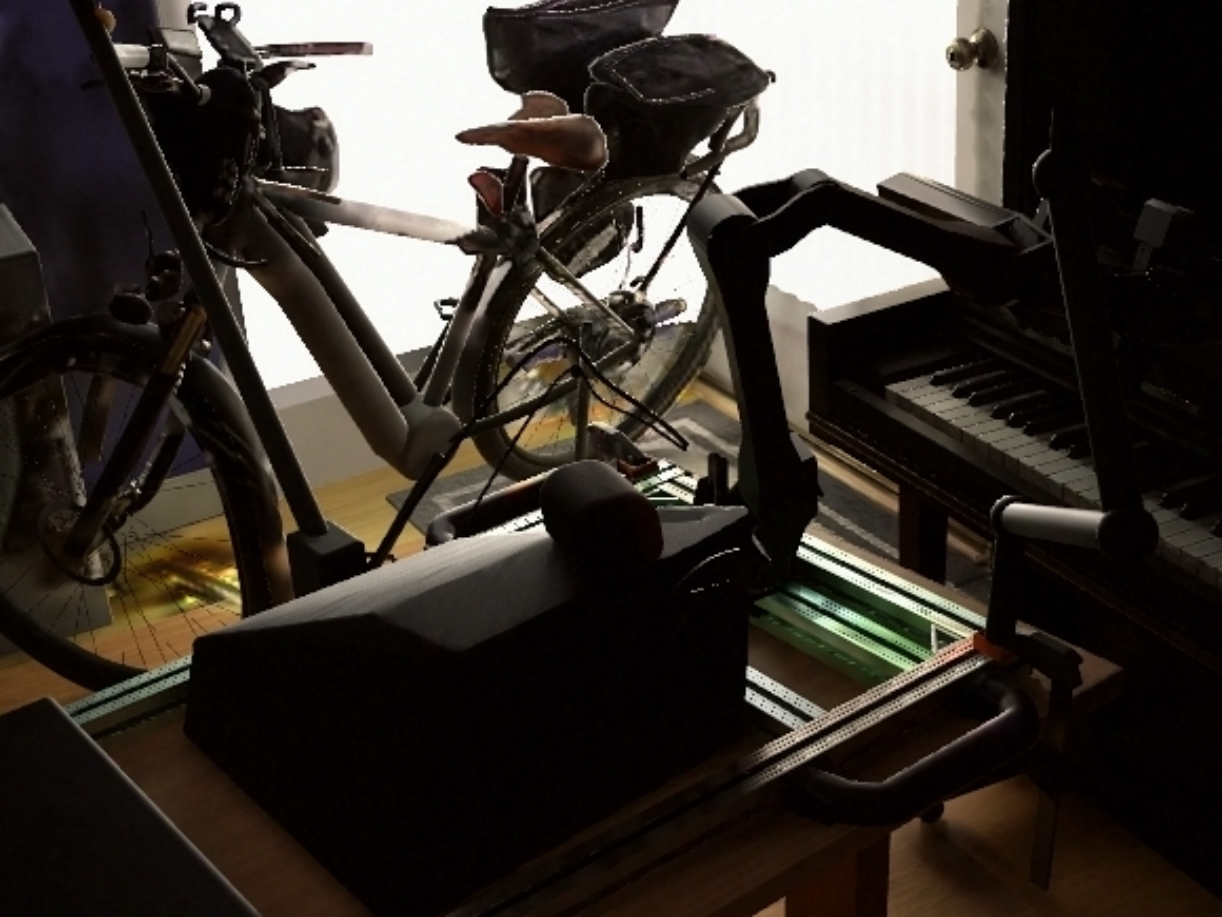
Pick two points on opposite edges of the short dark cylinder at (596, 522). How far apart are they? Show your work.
Actual size ≈ 7.4 cm
Edge pixels: (565, 554), (634, 486)
Apparent size = √((634 - 565)² + (554 - 486)²) = 97 px
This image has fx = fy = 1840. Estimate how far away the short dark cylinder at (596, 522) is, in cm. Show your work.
Distance from the camera = focal length × actual size / apparent size = 1840 × 7.4 / 97 = 140.4 cm
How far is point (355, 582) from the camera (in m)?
1.61
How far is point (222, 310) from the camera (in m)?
1.85
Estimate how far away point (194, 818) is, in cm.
151.1
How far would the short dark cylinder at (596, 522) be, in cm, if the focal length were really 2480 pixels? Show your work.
Distance from the camera = focal length × actual size / apparent size = 2480 × 7.4 / 97 = 189.2 cm
